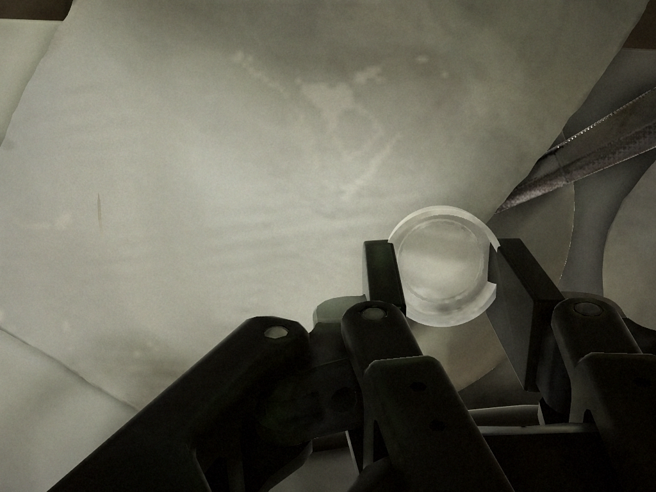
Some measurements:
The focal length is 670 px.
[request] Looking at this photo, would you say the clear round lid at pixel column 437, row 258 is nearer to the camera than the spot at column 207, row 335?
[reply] Yes.
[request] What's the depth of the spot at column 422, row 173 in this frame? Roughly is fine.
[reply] Roughly 23 centimetres.
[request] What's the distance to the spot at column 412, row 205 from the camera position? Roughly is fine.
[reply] Roughly 23 centimetres.
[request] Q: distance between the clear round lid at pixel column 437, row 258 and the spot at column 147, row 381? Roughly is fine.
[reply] Roughly 15 centimetres.
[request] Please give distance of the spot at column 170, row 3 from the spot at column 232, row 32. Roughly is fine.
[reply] Roughly 2 centimetres.
